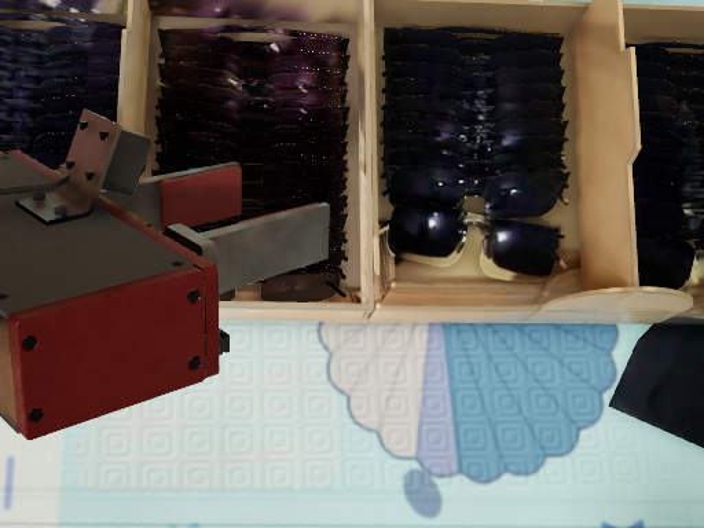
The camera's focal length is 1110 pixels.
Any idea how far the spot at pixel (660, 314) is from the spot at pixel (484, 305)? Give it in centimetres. 12.6 cm
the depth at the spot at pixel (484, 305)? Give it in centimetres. 74.6 cm
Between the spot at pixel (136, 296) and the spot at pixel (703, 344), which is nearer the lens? The spot at pixel (136, 296)
